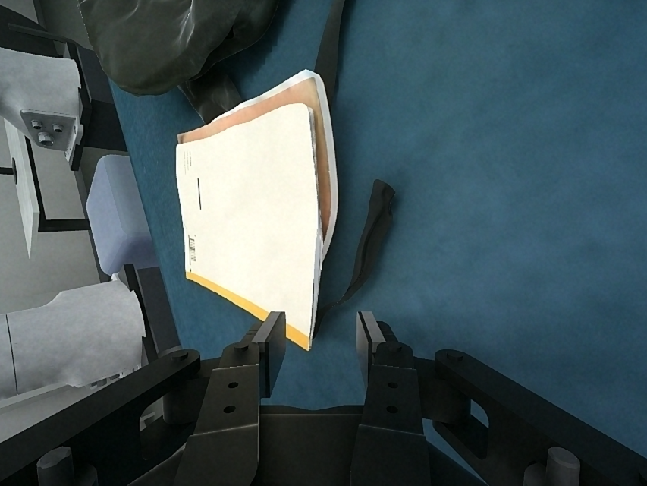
Q: Which of these two is further from the camera: point (239,275), the white paper booklet at (262,159)?
(A) point (239,275)
(B) the white paper booklet at (262,159)
A: (A) point (239,275)
Q: Can you tell how far point (310,289) is from the camera?
(A) 17.9 centimeters
(B) 12.5 centimeters
A: (A) 17.9 centimeters
Q: Check the photo: how much farther is point (89,33) than point (258,317)?
(A) 6.7 centimeters
(B) 10.6 centimeters
A: (A) 6.7 centimeters
Q: Need depth of point (25,74) from the camera.
(A) 27.9 centimeters
(B) 53.5 centimeters
A: (B) 53.5 centimeters
Q: Give me the direct distance from point (263,481) to the white paper booklet at (262,159).
(A) 17.9 centimeters
(B) 6.3 centimeters
(C) 3.8 centimeters
(D) 10.6 centimeters
A: (A) 17.9 centimeters
